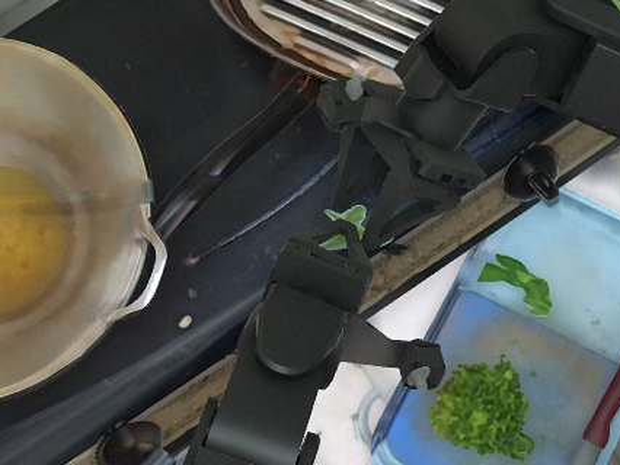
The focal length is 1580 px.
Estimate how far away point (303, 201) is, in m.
1.333
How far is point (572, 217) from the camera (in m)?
1.431
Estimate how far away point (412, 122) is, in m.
1.153
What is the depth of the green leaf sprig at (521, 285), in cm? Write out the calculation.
Real span ≈ 7.0 cm
Endpoints: (486, 263), (552, 305)
Span in the image = √((552 − 486)² + (305 − 263)²) = 78 px
Distance = focal length × real span / span in the image = 1580 × 7.0 / 78 = 141.8 cm
